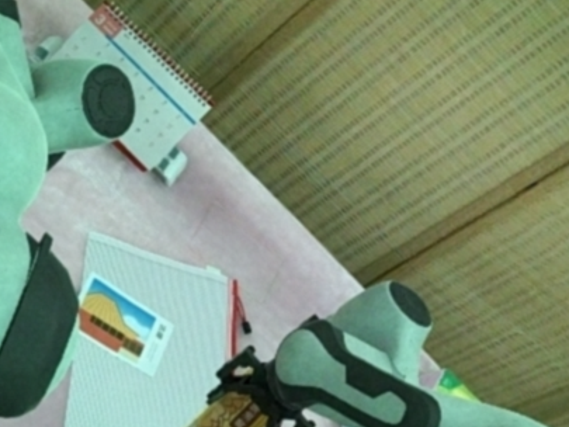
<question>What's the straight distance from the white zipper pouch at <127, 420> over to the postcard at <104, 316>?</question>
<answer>About 14 cm apart.</answer>
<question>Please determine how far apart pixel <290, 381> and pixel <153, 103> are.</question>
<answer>About 55 cm.</answer>
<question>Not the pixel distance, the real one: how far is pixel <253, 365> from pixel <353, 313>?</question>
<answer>Close to 19 cm.</answer>
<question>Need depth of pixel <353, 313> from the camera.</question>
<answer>Somewhere near 140 cm.</answer>
